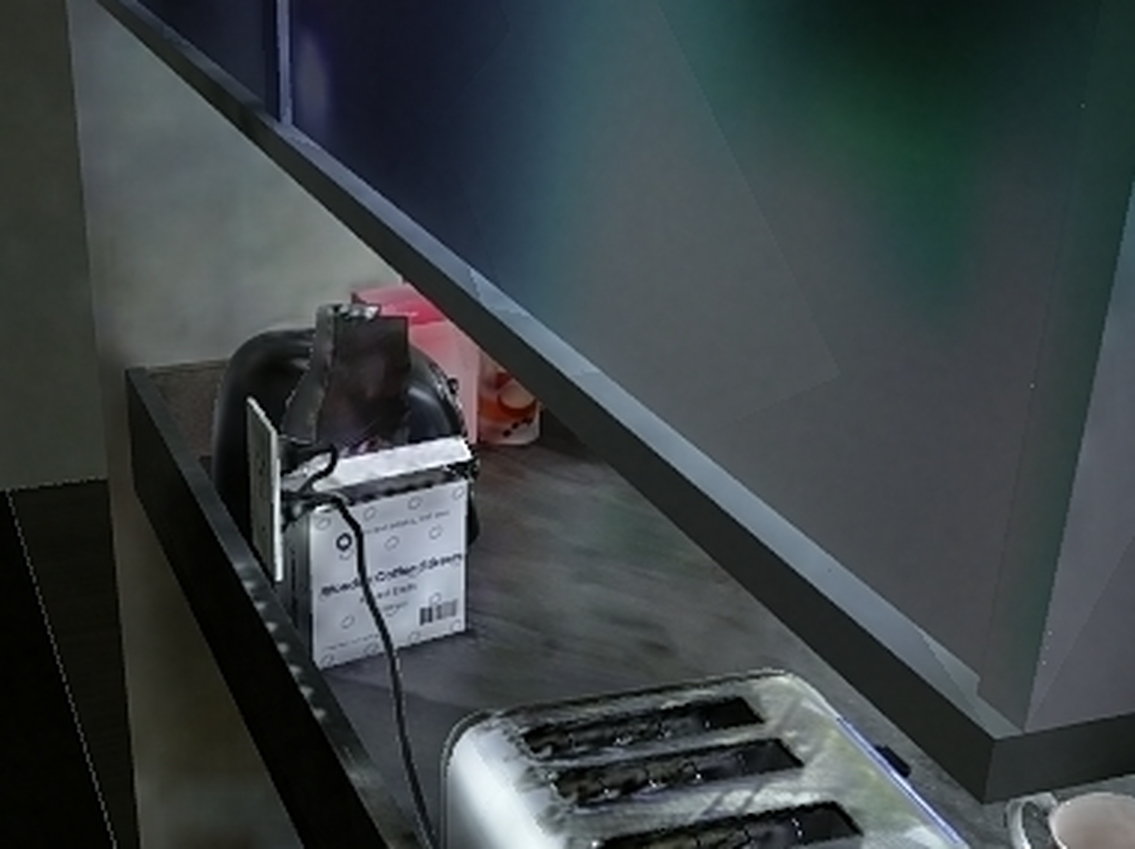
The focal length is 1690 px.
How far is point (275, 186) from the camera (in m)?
1.70
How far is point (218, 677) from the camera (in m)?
1.94
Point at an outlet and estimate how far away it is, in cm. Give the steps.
Pixel: (260, 504)
Edge pixels: (261, 408), (268, 571)
Size in the image = √((268 − 261)² + (571 − 408)²) = 163 px
True size ≈ 11.8 cm
Depth = focal length × true size / size in the image = 1690 × 11.8 / 163 = 122.3 cm
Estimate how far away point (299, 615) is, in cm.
138.3
